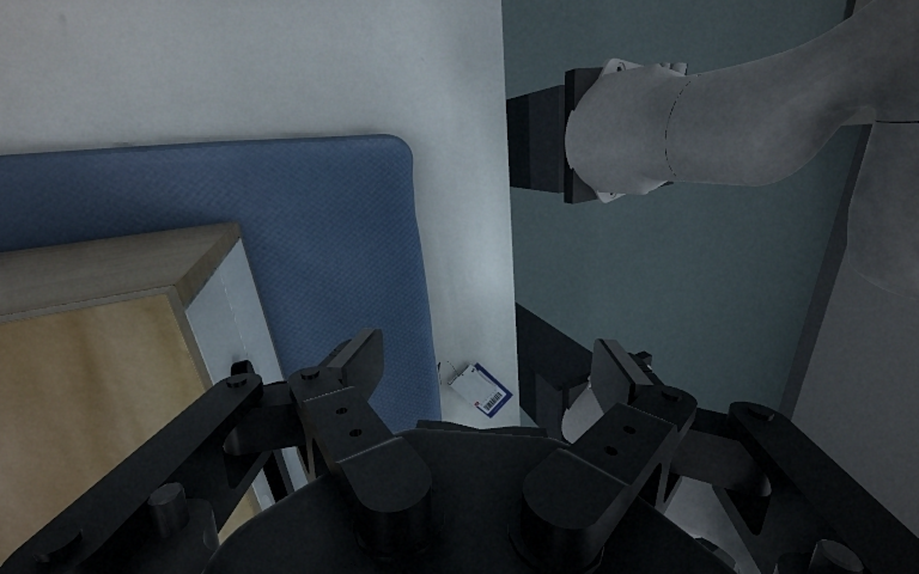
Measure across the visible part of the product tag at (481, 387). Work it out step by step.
True span ≈ 5.9 cm
Endpoints: (468, 402), (492, 375)
Apparent span = √((492 − 468)² + (402 − 375)²) = 36 px
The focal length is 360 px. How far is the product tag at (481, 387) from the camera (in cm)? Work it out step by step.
Distance from the camera = focal length × true span / apparent span = 360 × 5.9 / 36 = 59.0 cm
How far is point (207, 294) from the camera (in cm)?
21.2
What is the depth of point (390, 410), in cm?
47.7
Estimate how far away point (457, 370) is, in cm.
55.1
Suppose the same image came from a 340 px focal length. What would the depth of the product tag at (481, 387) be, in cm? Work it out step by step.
Distance from the camera = focal length × true span / apparent span = 340 × 5.9 / 36 = 55.7 cm
